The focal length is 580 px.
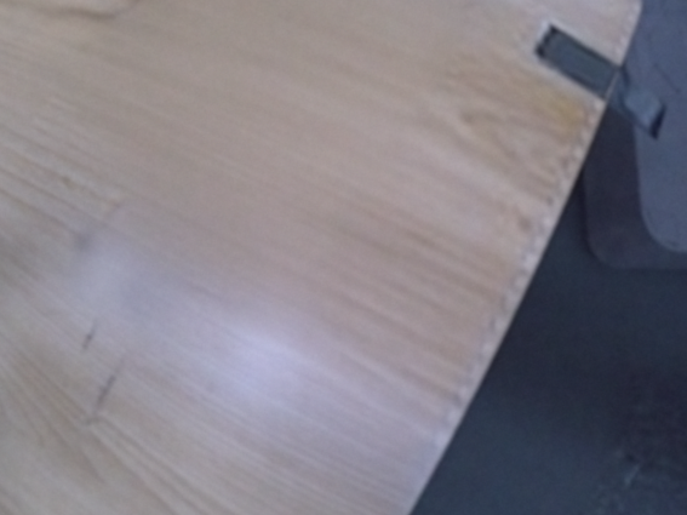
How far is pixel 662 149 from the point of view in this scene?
59.9 centimetres

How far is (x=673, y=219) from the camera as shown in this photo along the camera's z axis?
1.932 ft

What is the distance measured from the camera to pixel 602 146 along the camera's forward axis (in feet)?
2.323

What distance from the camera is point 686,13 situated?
619 millimetres

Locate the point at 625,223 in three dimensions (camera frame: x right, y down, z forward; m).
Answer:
(0.337, -0.045, 0.642)

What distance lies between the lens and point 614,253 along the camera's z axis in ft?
2.341

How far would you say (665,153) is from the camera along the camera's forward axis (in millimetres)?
598

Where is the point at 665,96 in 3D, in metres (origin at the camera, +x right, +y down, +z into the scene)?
(0.383, -0.199, 0.607)

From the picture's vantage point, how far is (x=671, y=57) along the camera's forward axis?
61.0cm

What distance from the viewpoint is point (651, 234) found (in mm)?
590

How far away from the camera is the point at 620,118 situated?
0.642 meters
